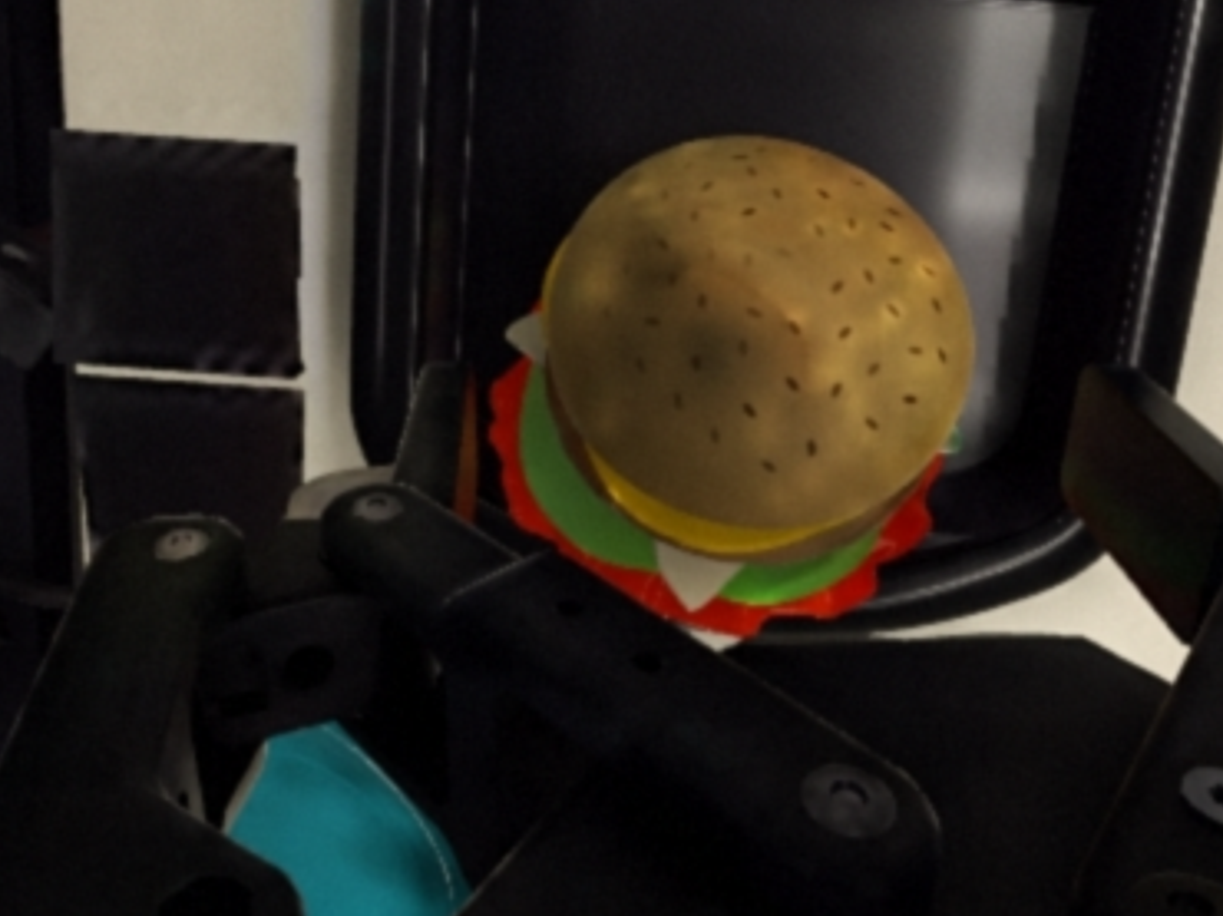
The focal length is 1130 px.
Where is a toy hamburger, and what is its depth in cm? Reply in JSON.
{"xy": [748, 467], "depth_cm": 15.5}
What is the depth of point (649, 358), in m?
0.158
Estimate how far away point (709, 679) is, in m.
0.084
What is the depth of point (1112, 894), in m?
0.069
